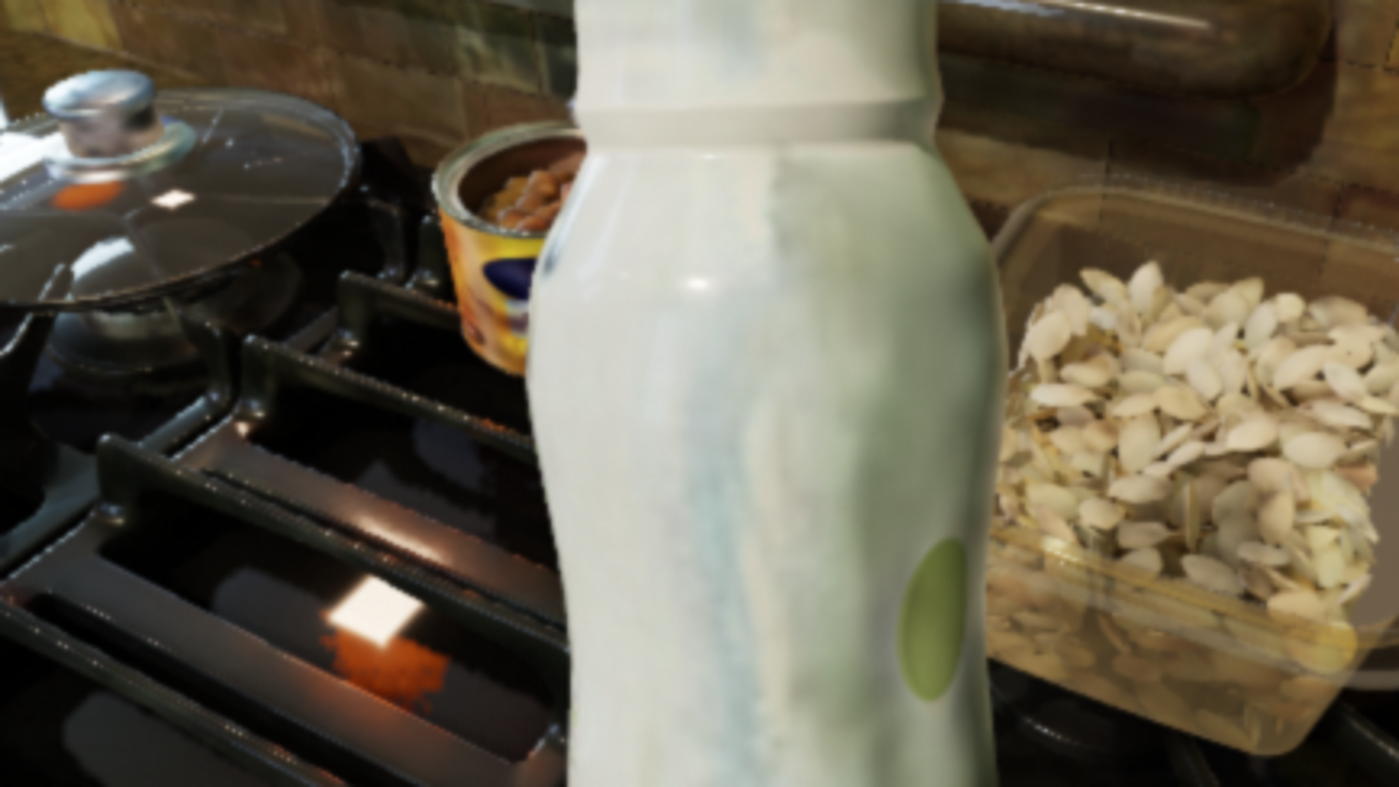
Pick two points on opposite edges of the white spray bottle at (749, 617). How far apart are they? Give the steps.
Physical size ≈ 4.5 cm
Edges: (568, 617), (986, 617)
Size in pixels = 986 - 568 = 418 px
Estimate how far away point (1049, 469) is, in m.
0.323
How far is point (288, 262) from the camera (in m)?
0.581
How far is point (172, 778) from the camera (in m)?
0.361
